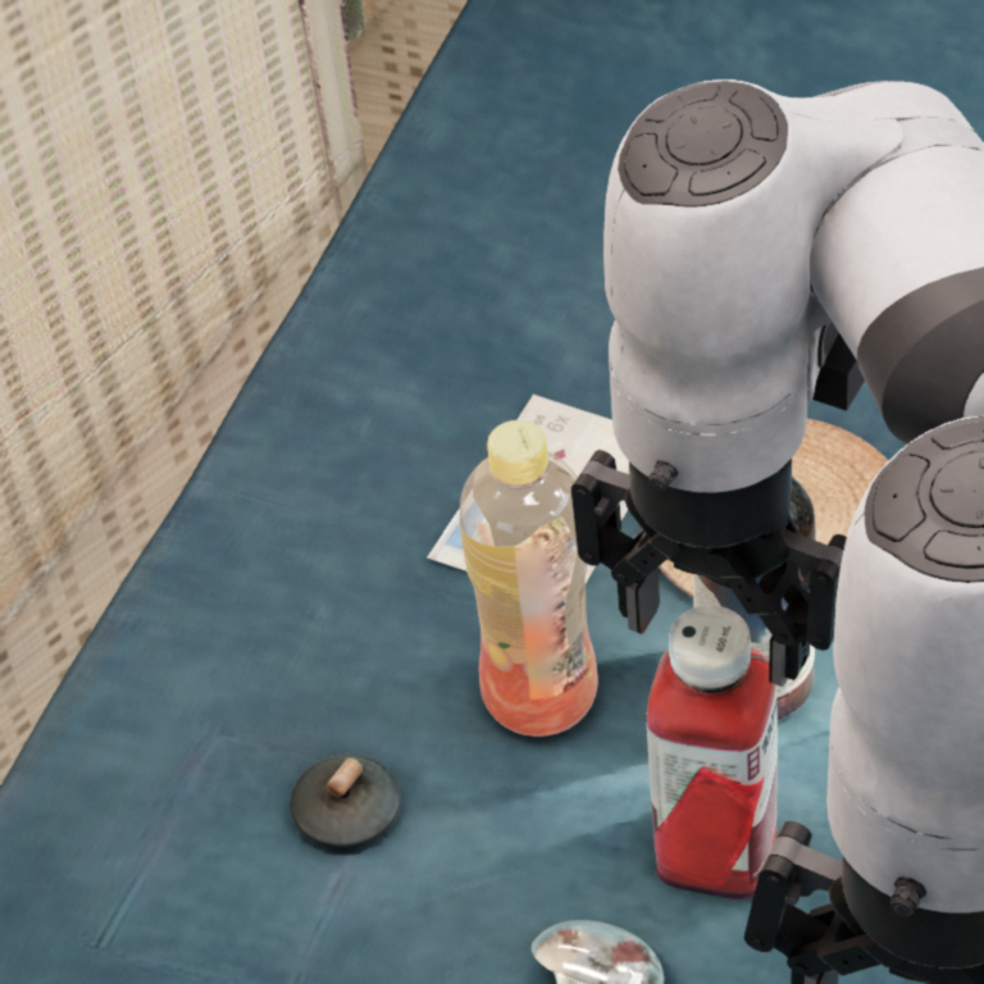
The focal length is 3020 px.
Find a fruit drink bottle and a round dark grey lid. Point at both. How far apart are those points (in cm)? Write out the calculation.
Fruit drink bottle: at (528, 637), depth ≈ 161.3 cm
Round dark grey lid: at (322, 812), depth ≈ 164.3 cm
Offset in the image plane ≈ 14.8 cm
Depth offset = 164.3 - 161.3 = 3.0 cm
Distance = √(offset in the image plane² + depth offset²) = √(14.8² + 3.0²) = 15.1 cm
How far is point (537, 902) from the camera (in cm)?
161.2
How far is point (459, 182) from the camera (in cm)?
198.1
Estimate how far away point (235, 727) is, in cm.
170.1
